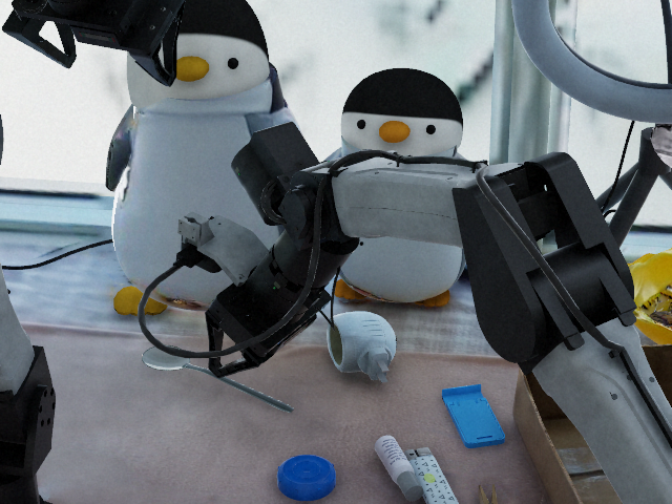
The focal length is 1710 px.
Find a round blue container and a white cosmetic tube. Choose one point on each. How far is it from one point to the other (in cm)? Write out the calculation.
Round blue container: pixel (299, 476), depth ≈ 142.6 cm
White cosmetic tube: pixel (387, 444), depth ≈ 145.3 cm
Offset in the image plane ≈ 7.8 cm
Depth offset = 145.3 - 142.6 = 2.7 cm
Total distance = sqrt(offset in the image plane^2 + depth offset^2) = sqrt(7.8^2 + 2.7^2) = 8.3 cm
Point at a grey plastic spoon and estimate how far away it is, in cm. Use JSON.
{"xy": [168, 361], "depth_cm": 159.9}
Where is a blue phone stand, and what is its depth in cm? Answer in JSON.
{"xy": [476, 420], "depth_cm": 150.6}
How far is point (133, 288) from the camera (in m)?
1.698
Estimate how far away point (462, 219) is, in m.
1.156
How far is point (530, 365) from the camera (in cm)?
116.3
